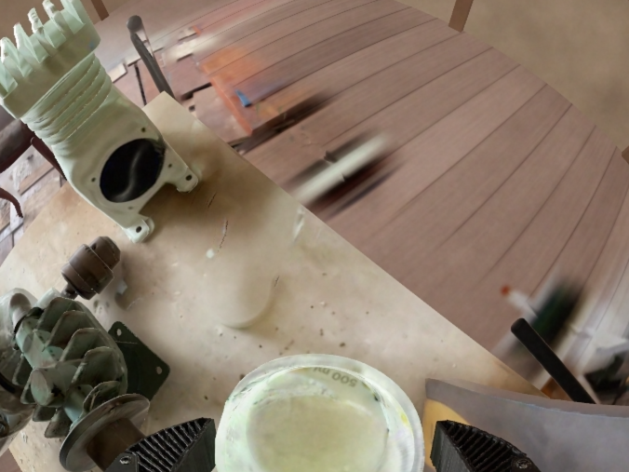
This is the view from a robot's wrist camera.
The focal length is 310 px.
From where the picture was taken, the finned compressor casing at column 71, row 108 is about 7 inches away.
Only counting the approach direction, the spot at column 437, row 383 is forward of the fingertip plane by 4 inches.
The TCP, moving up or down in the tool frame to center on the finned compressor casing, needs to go 8 inches up.
